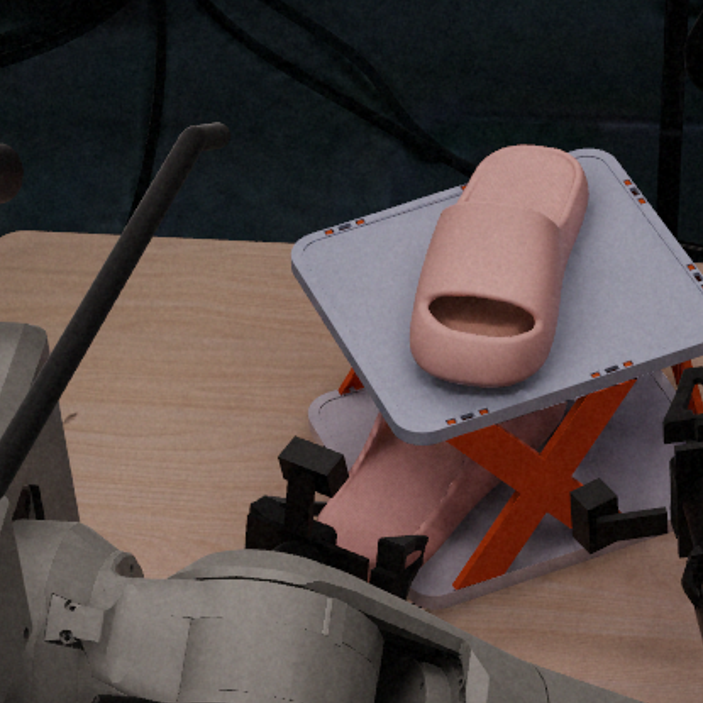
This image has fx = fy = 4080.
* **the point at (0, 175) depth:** 2.01 m.
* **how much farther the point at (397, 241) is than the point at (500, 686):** 0.94 m.
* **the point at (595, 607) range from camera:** 2.93 m.
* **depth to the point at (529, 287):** 2.86 m.
